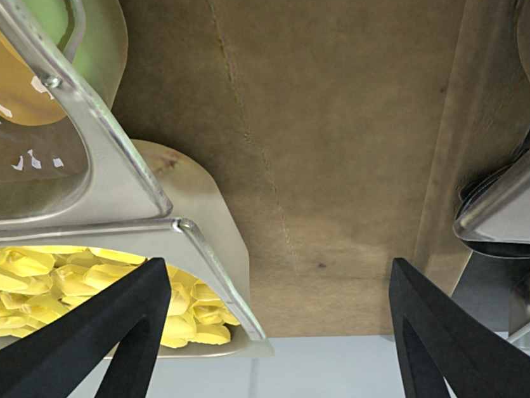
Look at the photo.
<question>Along the gripper's pointing direction, would the spot at pixel (111, 176) lie beyond a 9.2 centimeters advance?
1: No 2: Yes</question>
<answer>1</answer>
<question>how far forward must the claw go to be level with the spot at pixel (203, 209)
1: 63 centimeters 2: 14 centimeters 3: 29 centimeters</question>
<answer>2</answer>
<question>Does the spot at pixel (111, 176) appear on the right-hand side relative to the gripper?
1: Yes 2: No</question>
<answer>2</answer>
<question>For alignment with the spot at pixel (203, 209), what lateral step should the arm take?
1: right 6 centimeters 2: left 6 centimeters</question>
<answer>2</answer>
